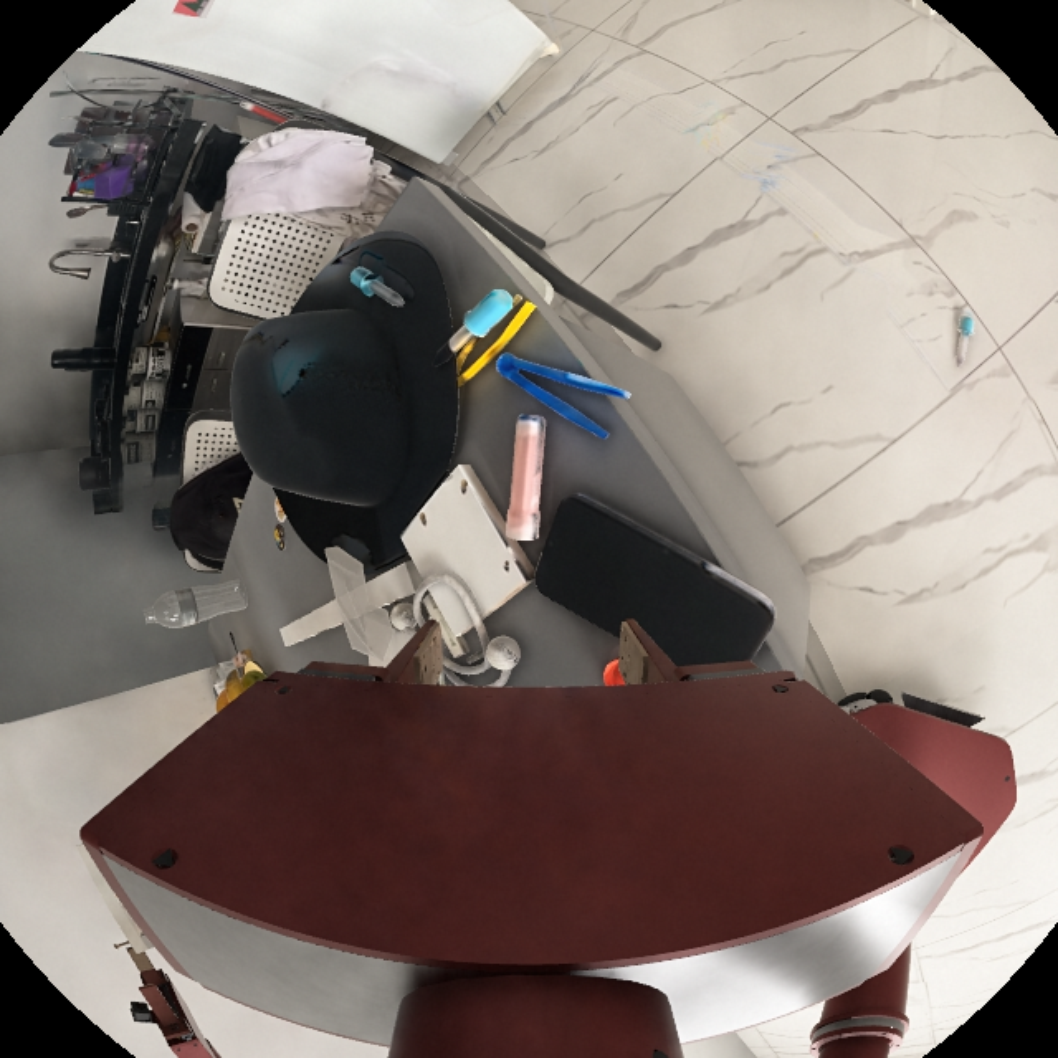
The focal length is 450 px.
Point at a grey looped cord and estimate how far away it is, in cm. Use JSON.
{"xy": [501, 650], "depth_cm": 34.8}
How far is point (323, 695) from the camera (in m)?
0.095
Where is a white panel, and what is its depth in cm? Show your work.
Location: (437, 538)
Opposite edges: (431, 497), (499, 607)
Span in the image = √((499 − 431)² + (607 − 497)²) = 129 px
Real span ≈ 11.1 cm
Distance from the camera = focal length × real span / span in the image = 450 × 11.1 / 129 = 38.7 cm
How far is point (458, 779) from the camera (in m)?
0.068
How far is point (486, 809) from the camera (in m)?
0.061
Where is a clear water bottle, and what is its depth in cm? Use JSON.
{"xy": [199, 602], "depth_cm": 67.4}
